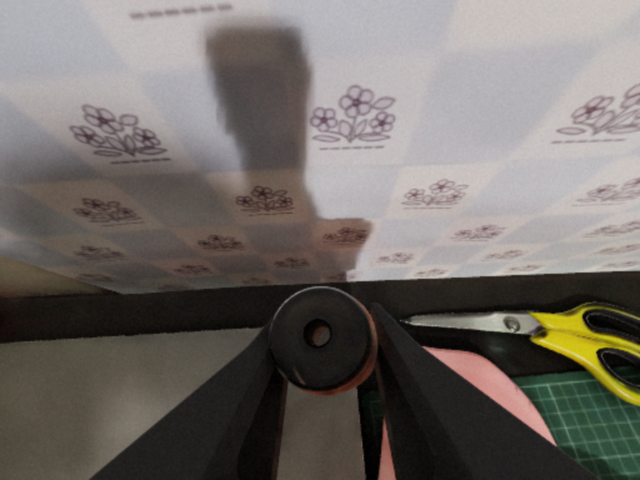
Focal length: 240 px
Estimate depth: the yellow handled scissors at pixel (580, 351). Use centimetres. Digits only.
20.3
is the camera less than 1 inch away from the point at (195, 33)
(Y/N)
N
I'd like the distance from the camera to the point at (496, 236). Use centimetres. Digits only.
16.1
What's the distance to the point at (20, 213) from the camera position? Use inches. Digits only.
4.9
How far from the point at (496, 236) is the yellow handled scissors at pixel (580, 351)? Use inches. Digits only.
5.8
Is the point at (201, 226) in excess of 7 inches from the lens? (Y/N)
N
